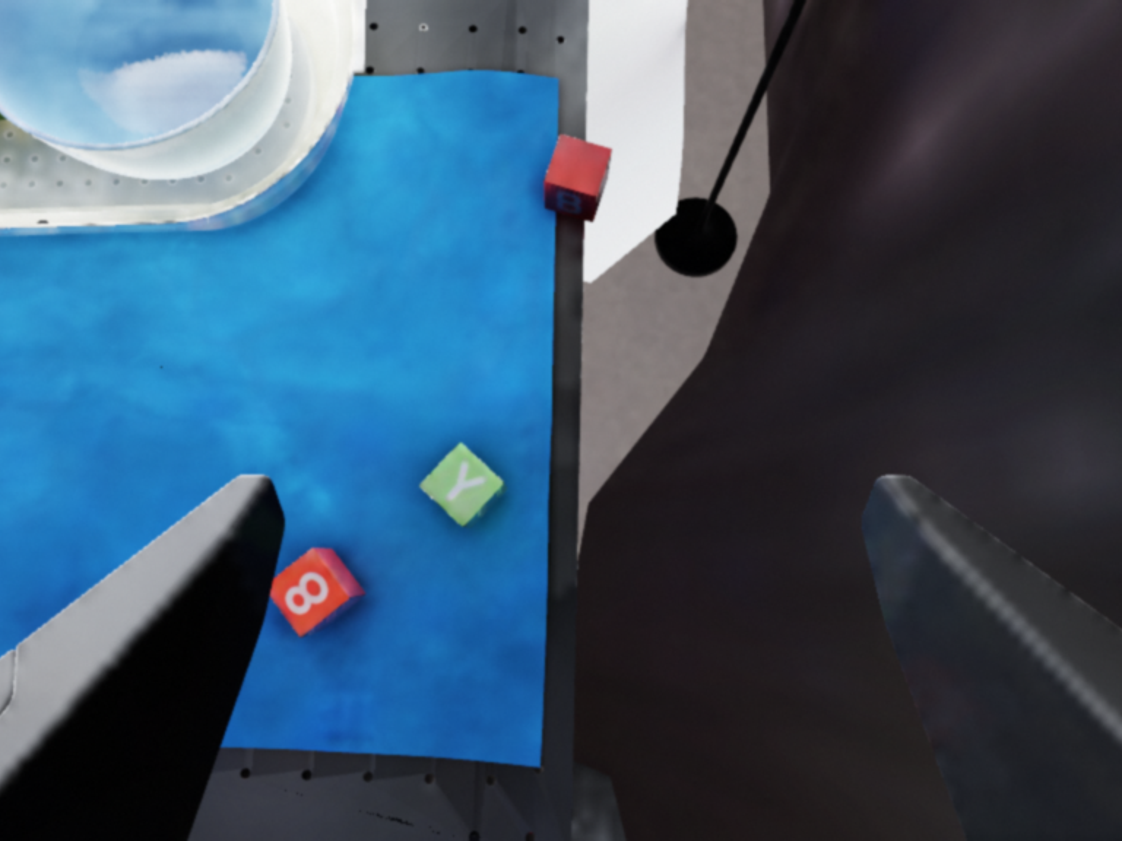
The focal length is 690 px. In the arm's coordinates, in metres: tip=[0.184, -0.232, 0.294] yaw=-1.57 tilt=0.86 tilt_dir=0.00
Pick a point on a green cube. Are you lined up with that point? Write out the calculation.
Green cube: at (462, 494)
Spot straight below the gripper: (559, 540)
Gap right in the image ≈ -0.048 m
Gap up in the image ≈ 0.021 m
Image right, in the arm's axes = (cos(yaw), sin(yaw)) = (cos(-1.57), sin(-1.57)) = (0.001, -1.000)
Image up, in the arm's axes = (-sin(yaw), cos(yaw)) = (1.000, 0.001)
Move = gap right × image right + gap up × image up = -0.048 × (0.001, -1.000) + 0.021 × (1.000, 0.001) = (0.021, 0.048) m
New position = tip + move = (0.184, -0.232) + (0.021, 0.048) = (0.205, -0.184) m
Length of the move = √(0.021² + 0.048²) = 0.052 m
Lined up (within 0.02 m)? 0.052 ≥ 0.02, so no
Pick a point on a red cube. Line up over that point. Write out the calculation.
Red cube: at (569, 191)
Spot straight below the gripper: (559, 540)
Gap right in the image ≈ 0.004 m
Gap up in the image ≈ 0.182 m
Image right, in the arm's axes = (cos(yaw), sin(yaw)) = (cos(-1.57), sin(-1.57)) = (0.001, -1.000)
Image up, in the arm's axes = (-sin(yaw), cos(yaw)) = (1.000, 0.001)
Move = gap right × image right + gap up × image up = 0.004 × (0.001, -1.000) + 0.182 × (1.000, 0.001) = (0.182, -0.004) m
New position = tip + move = (0.184, -0.232) + (0.182, -0.004) = (0.366, -0.236) m
Length of the move = √(0.182² + (-0.004)²) = 0.182 m
Lined up before the move (within 0.02 m)? 0.182 ≥ 0.02, so no
